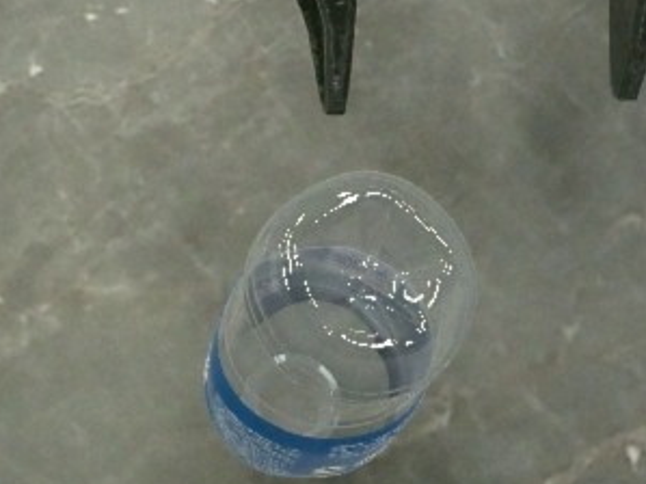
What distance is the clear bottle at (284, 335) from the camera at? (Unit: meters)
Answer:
1.2
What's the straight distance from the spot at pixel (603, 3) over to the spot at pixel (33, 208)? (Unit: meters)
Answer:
0.2
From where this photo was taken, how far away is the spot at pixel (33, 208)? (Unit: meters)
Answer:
1.4
